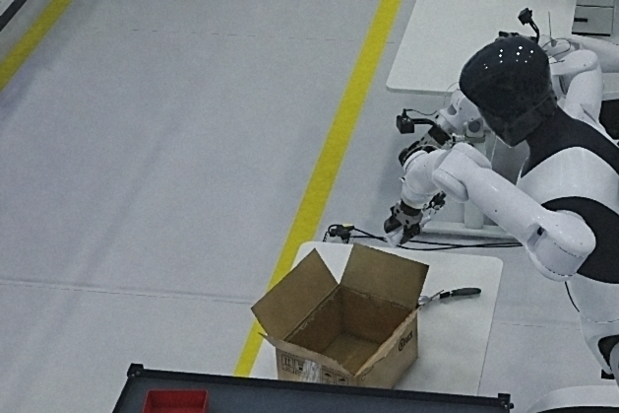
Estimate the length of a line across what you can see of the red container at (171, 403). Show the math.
Actual size ≈ 13.2 cm
Edges: (142, 411), (207, 411)
Size in pixels = 207 − 142 = 65 px
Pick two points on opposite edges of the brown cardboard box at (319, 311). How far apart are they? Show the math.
Actual size ≈ 41.0 cm
Edges: (253, 306), (417, 319)
Size in pixels = √((417 − 253)² + (319 − 306)²) = 165 px
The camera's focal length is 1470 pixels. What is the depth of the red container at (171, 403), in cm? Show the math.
Distance from the camera = focal length × actual size / size in pixels = 1470 × 13.2 / 65 = 298.5 cm
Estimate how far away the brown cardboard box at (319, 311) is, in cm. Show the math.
Distance from the camera = focal length × actual size / size in pixels = 1470 × 41.0 / 165 = 365.3 cm
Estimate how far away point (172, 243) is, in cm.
542.7
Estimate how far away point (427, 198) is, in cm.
367.0
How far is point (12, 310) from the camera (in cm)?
512.1
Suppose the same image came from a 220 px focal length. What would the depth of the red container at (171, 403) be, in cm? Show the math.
Distance from the camera = focal length × actual size / size in pixels = 220 × 13.2 / 65 = 44.7 cm
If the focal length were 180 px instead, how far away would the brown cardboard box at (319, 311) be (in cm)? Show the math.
Distance from the camera = focal length × actual size / size in pixels = 180 × 41.0 / 165 = 44.7 cm
